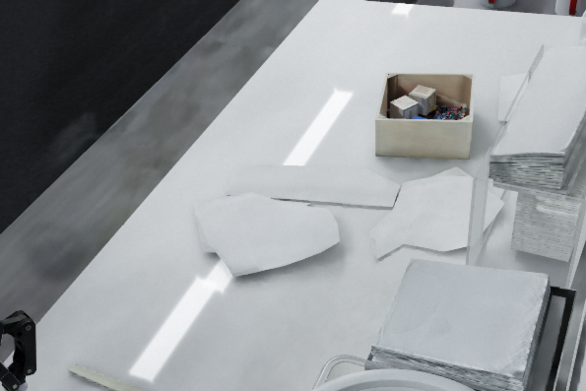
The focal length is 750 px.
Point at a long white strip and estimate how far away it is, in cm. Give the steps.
Pixel: (360, 190)
Edges: (232, 176), (398, 189)
Size in pixels = sqrt((398 - 232)**2 + (189 - 176)**2) = 167 px
Real size ~ 23.9 cm
Distance from the camera = focal length * real size / size in pixels = 750 * 23.9 / 167 = 107.3 cm
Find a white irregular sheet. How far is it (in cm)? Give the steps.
Pixel: (292, 236)
Edges: (200, 242), (333, 216)
Size in pixels = sqrt((333 - 200)**2 + (242 - 216)**2) = 136 px
Real size ~ 17.6 cm
Distance from the camera = focal length * real size / size in pixels = 750 * 17.6 / 136 = 97.1 cm
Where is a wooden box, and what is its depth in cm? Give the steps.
Pixel: (439, 134)
Edges: (376, 113), (472, 116)
Size in pixels = sqrt((472 - 376)**2 + (116 - 113)**2) = 96 px
Real size ~ 13.0 cm
Distance from the camera = focal length * real size / size in pixels = 750 * 13.0 / 96 = 101.6 cm
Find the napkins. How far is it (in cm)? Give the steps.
Pixel: (435, 308)
Edges: (393, 300), (541, 338)
Size in pixels = sqrt((541 - 393)**2 + (338 - 300)**2) = 153 px
Real size ~ 13.2 cm
Distance from the camera = focal length * real size / size in pixels = 750 * 13.2 / 153 = 64.7 cm
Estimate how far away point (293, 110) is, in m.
1.215
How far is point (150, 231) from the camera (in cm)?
103.0
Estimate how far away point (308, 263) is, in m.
0.940
